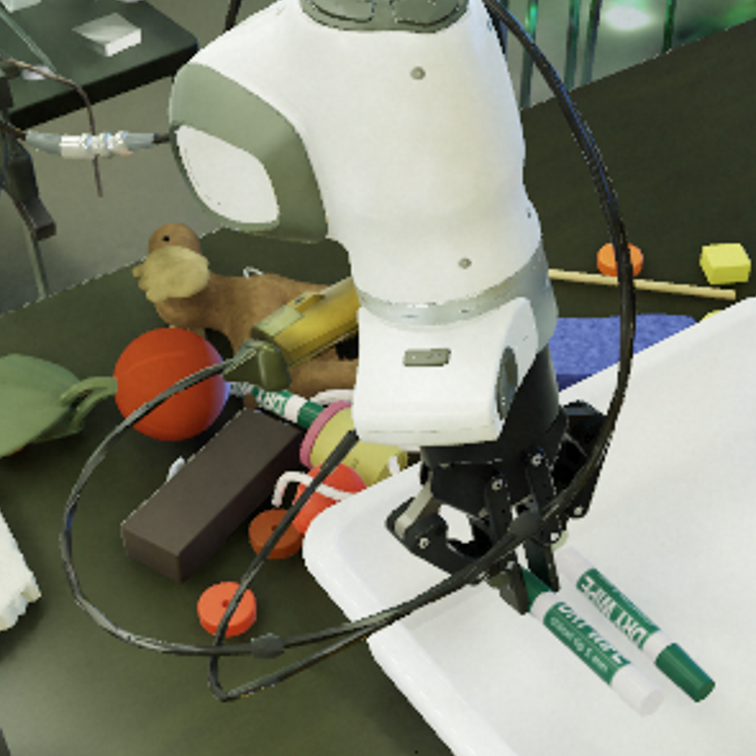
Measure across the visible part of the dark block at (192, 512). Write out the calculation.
True size: about 13.2 cm
Endpoints: (142, 563), (283, 422)
Size in pixels = sqrt((283 - 142)^2 + (563 - 422)^2) = 199 px
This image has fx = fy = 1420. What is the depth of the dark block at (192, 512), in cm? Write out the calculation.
Distance from the camera = focal length * true size / size in pixels = 1420 * 13.2 / 199 = 94.2 cm
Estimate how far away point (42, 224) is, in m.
1.13
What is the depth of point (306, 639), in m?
0.65
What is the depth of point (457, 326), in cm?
61.9
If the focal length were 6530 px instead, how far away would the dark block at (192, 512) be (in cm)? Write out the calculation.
Distance from the camera = focal length * true size / size in pixels = 6530 * 13.2 / 199 = 433.1 cm
